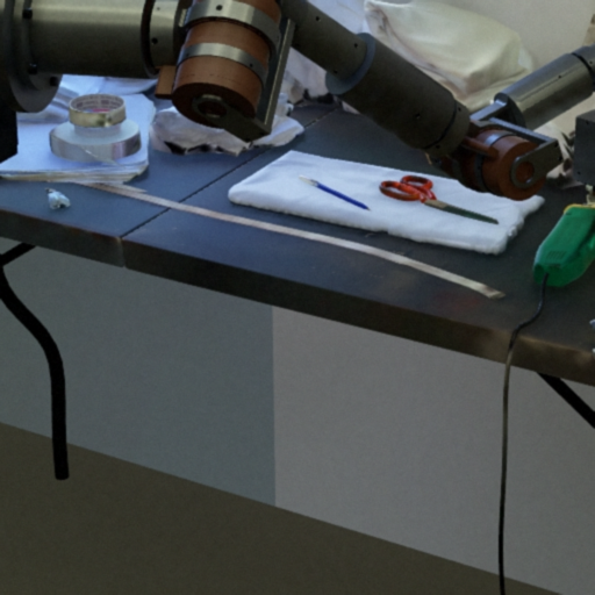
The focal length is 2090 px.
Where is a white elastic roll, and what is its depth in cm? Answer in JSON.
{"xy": [74, 147], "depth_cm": 289.6}
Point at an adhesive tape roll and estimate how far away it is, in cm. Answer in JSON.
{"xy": [92, 102], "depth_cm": 296.5}
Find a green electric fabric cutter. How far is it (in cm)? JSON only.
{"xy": [561, 246], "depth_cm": 255.3}
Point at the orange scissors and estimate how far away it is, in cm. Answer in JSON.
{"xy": [402, 184], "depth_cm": 279.7}
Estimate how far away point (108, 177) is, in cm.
287.6
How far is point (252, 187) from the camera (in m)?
2.810
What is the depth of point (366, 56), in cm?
215.1
